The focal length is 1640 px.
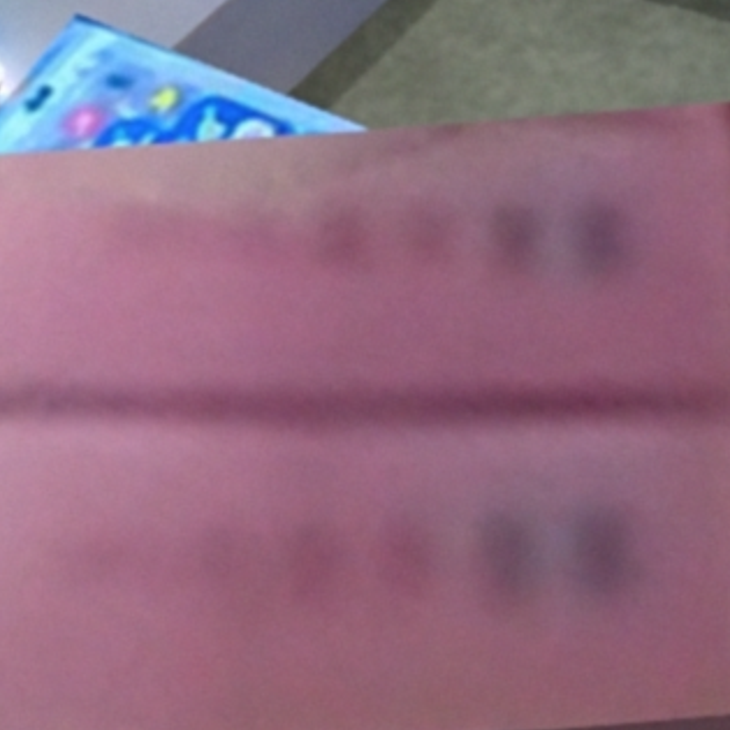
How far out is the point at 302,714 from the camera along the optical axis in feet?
0.363

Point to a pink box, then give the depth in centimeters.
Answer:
(325, 684), 11.2 centimeters

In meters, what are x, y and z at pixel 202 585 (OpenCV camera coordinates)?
(-0.011, 0.016, 0.116)

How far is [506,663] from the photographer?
0.112 metres

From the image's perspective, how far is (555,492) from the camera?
120 mm

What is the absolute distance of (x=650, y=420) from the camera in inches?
4.88

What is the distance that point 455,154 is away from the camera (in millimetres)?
140

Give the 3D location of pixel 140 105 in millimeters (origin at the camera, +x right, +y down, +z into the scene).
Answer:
(-70, -80, 508)

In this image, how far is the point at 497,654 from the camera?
0.370 ft

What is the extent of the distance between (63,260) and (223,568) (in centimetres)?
3.1

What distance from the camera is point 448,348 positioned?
12.8cm

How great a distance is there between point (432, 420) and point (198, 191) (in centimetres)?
3.0

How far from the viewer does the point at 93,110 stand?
0.510m
